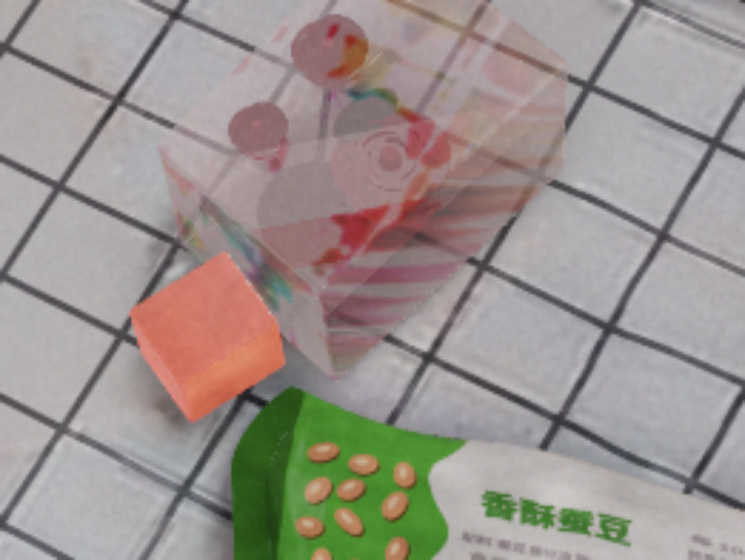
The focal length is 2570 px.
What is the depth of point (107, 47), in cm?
90.4
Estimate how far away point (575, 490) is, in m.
0.801
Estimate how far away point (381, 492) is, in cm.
80.4
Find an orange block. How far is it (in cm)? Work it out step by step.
Pixel: (238, 344)
Opposite edges: (174, 281), (243, 391)
Apparent span = √((243 − 174)² + (391 − 281)²) = 130 px
Real span ≈ 4.4 cm
Distance from the camera = focal length × real span / apparent span = 2570 × 4.4 / 130 = 87.0 cm
